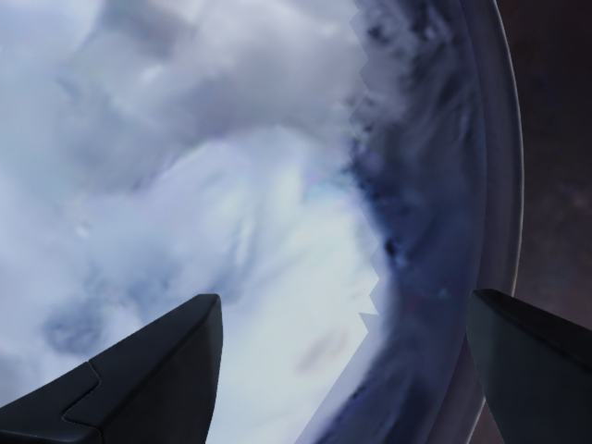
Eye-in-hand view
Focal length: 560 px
The depth of point [5, 35] is 23.4 cm.
Relative to the camera, point [123, 310] sits at a depth of 22.0 cm.
Measured from the camera, point [255, 55] is 23.2 cm away.
